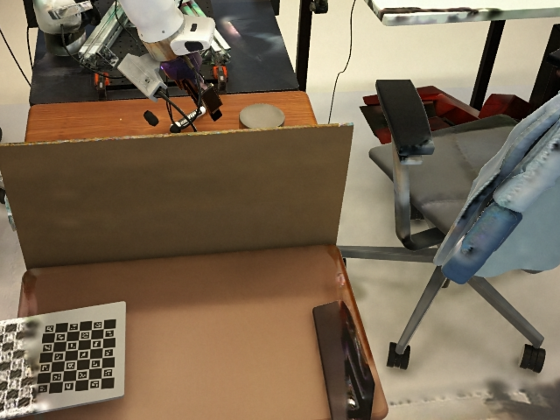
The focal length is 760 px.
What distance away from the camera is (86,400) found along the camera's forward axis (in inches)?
46.40

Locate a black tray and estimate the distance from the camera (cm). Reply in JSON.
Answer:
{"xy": [353, 388], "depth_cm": 124.8}

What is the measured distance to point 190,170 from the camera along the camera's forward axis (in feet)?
4.359

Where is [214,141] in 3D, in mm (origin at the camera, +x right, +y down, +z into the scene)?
(-111, -117, 1295)

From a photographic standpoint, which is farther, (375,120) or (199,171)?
(375,120)

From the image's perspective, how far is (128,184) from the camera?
1.329m

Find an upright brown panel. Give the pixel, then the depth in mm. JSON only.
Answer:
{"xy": [215, 172], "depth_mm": 1342}

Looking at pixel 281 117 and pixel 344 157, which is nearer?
pixel 344 157

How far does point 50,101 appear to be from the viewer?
1.652m

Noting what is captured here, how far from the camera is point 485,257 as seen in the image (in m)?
1.537

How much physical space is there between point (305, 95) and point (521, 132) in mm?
482

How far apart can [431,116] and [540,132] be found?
106.3 centimetres

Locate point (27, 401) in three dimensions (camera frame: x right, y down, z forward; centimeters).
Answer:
(-39.2, 29.7, 117.3)

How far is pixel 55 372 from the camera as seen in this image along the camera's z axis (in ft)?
3.983

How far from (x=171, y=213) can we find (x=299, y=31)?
1394 millimetres

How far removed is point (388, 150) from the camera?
2.006m

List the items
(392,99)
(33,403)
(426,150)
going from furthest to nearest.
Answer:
(392,99)
(426,150)
(33,403)

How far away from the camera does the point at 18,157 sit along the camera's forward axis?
1.254 meters

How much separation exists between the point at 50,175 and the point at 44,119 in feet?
1.071
